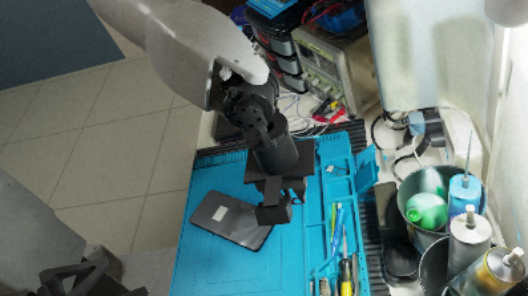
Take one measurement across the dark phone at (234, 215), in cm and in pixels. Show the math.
Actual size ≈ 7.5 cm
Endpoints: (224, 238), (241, 200)
Size in the image = √((241 - 224)² + (238 - 200)²) = 42 px
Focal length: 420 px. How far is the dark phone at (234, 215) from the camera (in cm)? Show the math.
Distance from the camera = focal length × actual size / size in the image = 420 × 7.5 / 42 = 75.0 cm
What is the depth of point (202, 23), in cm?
52.5
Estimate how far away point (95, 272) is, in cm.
49.9
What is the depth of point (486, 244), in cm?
43.7
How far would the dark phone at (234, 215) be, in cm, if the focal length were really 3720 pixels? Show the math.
Distance from the camera = focal length × actual size / size in the image = 3720 × 7.5 / 42 = 664.3 cm
